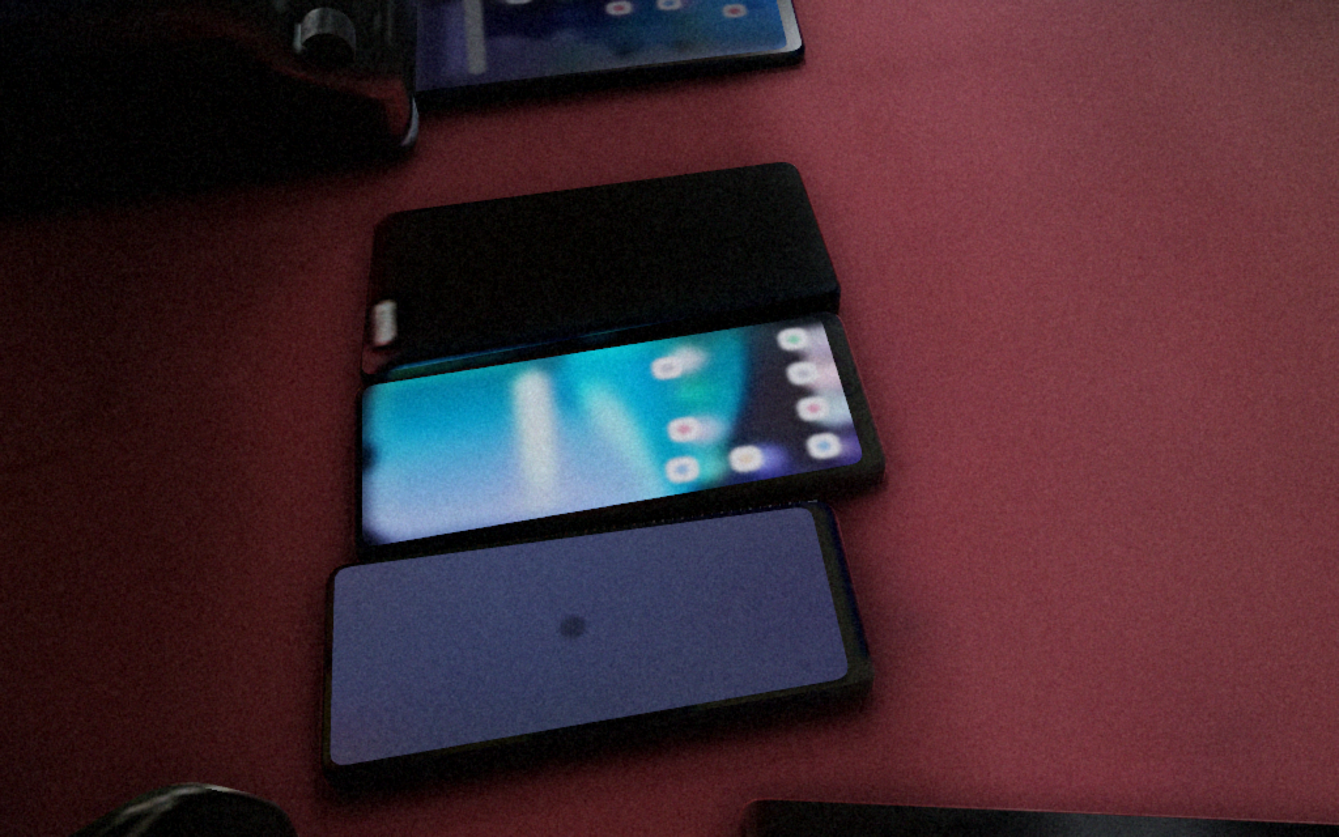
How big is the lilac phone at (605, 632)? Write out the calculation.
Physical span: about 15.4 cm
Edge pixels: (321, 683), (855, 588)
Apparent span = sqrt((855 - 321)^2 + (683 - 588)^2) = 542 px
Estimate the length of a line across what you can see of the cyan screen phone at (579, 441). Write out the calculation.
Physical span: about 16.5 cm
Edge pixels: (353, 477), (868, 397)
Apparent span = sqrt((868 - 353)^2 + (477 - 397)^2) = 521 px
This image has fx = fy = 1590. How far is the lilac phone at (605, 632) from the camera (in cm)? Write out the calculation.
Distance from the camera = focal length * physical span / apparent span = 1590 * 15.4 / 542 = 45.2 cm
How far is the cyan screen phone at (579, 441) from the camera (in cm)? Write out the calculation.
Distance from the camera = focal length * physical span / apparent span = 1590 * 16.5 / 521 = 50.4 cm
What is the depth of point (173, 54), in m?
0.576
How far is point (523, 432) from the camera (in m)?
0.507
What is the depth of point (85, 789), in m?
0.440
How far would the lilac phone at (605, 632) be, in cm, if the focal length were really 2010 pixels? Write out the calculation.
Distance from the camera = focal length * physical span / apparent span = 2010 * 15.4 / 542 = 57.1 cm
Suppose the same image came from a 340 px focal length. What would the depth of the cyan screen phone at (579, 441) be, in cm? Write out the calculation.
Distance from the camera = focal length * physical span / apparent span = 340 * 16.5 / 521 = 10.8 cm
